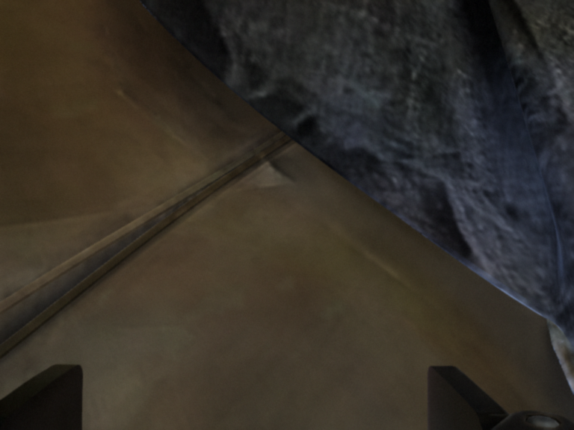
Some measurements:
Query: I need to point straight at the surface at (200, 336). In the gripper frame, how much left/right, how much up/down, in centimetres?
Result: It's 3.7 cm left and 1.7 cm down.
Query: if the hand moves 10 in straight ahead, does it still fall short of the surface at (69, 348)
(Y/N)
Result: N
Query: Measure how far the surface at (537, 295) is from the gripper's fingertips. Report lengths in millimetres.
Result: I estimate 227 mm.
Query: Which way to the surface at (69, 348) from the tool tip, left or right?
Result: Left for the surface at (69, 348).
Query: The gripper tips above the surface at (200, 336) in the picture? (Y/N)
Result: N.
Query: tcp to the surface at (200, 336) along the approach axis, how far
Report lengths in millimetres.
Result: The surface at (200, 336): 134 mm.
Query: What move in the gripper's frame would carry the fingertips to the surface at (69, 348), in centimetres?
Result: Move the gripper 9.9 cm left, 1.9 cm down and 11.7 cm forward.
